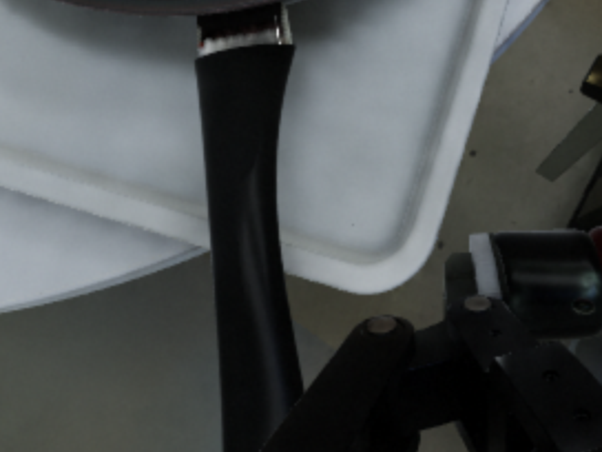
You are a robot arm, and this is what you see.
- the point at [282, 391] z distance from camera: 0.222 metres
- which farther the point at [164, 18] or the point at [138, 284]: the point at [138, 284]
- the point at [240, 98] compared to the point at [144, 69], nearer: the point at [240, 98]
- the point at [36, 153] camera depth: 0.336 metres
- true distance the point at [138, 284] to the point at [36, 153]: 0.801 metres
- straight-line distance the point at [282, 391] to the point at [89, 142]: 0.176 metres
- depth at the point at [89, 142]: 0.334 metres
